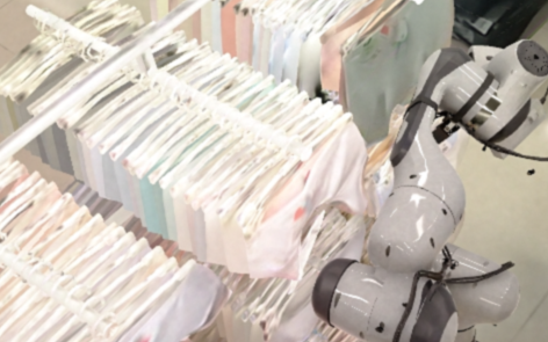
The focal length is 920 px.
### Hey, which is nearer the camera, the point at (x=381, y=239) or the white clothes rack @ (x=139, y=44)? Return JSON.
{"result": "point at (x=381, y=239)"}

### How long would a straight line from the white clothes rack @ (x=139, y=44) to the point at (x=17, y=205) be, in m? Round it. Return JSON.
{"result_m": 0.3}

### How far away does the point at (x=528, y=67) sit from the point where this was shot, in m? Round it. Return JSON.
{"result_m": 1.4}

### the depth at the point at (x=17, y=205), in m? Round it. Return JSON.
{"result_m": 1.5}

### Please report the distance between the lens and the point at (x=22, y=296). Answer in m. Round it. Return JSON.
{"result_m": 1.3}

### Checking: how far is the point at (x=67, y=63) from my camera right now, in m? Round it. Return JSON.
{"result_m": 1.7}

